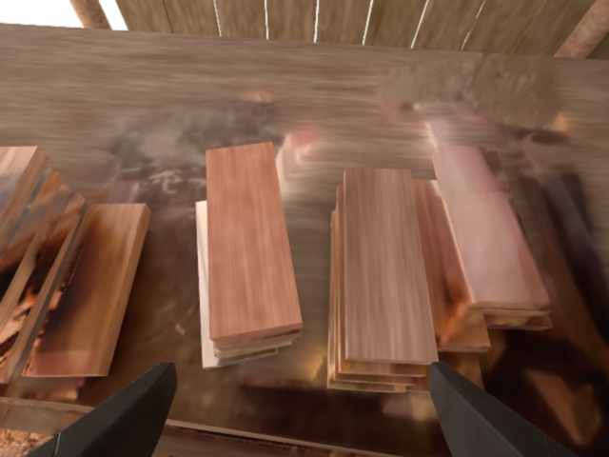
Depth of the reddish plank @ 252,213 from the viewer?
About 29.4 centimeters.
I want to know how far the orange-brown plank @ 103,243 is from the camera.
About 36.8 centimeters.
How far does pixel 252,251 lie from the point of view of this shot?
About 27.4 centimeters.
What is the distance between the camera and pixel 262,185?
About 31.1 centimeters.
Camera-to-pixel 5,339 range?
About 30.2 centimeters.
What's the distance to pixel 500,220 from the camera position?
About 33.4 centimeters.
is the camera less than 50 centimeters away from pixel 488,266
True or false?
True.
Measured from the camera, is pixel 385,200 farther than pixel 145,408? True or false?
True.
